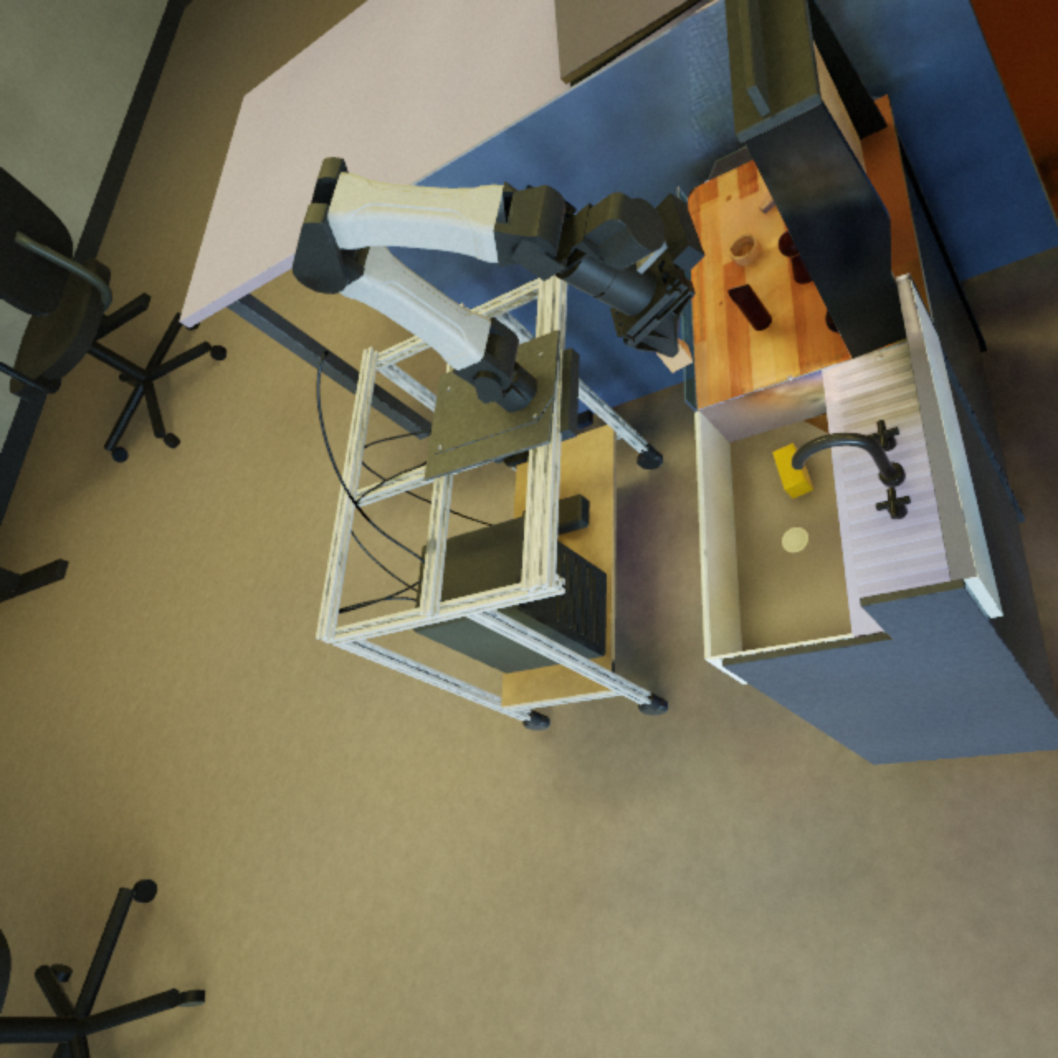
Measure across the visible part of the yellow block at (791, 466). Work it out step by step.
Physical size ≈ 6.6 cm
Opposite edges: (784, 446), (801, 495)
Size in the image = sqrt((801 - 784)^2 + (495 - 446)^2) = 52 px
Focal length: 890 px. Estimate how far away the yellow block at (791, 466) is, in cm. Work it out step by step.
Distance from the camera = focal length * physical size / size in the image = 890 * 6.6 / 52 = 113.0 cm
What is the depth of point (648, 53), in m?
1.24
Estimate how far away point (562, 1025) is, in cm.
150.6
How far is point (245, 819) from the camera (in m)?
2.20
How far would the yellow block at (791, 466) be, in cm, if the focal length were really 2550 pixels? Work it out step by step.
Distance from the camera = focal length * physical size / size in the image = 2550 * 6.6 / 52 = 323.7 cm
